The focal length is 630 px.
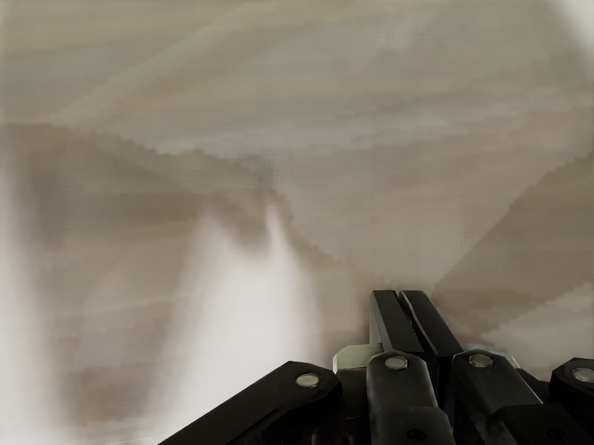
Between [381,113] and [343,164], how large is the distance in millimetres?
32

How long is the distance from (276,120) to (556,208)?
0.104 meters

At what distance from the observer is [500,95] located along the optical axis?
0.247m

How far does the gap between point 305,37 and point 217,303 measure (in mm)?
141

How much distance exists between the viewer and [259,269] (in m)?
0.194

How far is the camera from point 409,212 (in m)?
0.208

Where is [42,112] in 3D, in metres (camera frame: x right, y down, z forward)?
(-0.099, -0.042, 0.245)

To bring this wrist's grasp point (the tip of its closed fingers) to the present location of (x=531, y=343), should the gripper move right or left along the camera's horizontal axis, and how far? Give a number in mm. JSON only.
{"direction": "right", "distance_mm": 38}

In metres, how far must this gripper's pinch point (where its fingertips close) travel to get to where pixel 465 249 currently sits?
0.041

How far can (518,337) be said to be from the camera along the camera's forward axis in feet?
0.581

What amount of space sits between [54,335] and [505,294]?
13.1 cm

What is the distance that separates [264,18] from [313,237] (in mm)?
131

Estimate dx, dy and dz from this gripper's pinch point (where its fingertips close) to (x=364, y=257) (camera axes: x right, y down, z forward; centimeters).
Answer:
(-0.6, -1.7, 2.5)

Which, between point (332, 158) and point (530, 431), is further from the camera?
point (332, 158)

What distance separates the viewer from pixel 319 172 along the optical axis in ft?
0.725

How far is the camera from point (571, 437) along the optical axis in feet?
0.314

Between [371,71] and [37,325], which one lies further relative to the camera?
[371,71]

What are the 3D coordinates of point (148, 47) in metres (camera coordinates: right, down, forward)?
(-0.064, -0.076, 0.273)

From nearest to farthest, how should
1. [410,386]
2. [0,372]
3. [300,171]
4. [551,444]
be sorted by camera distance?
[551,444] < [410,386] < [0,372] < [300,171]

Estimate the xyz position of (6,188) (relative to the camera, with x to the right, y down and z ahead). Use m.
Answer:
(-0.100, -0.012, 0.218)

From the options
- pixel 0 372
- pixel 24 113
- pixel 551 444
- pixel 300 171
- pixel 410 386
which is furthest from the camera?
pixel 24 113

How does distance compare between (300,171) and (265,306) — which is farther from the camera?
(300,171)

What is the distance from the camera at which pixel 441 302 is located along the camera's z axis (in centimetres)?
18.5

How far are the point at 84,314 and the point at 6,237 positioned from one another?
43mm

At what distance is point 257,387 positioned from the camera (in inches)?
4.57

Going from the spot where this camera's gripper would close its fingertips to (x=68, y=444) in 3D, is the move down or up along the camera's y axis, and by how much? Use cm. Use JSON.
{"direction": "down", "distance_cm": 2.8}

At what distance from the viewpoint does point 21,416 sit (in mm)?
163
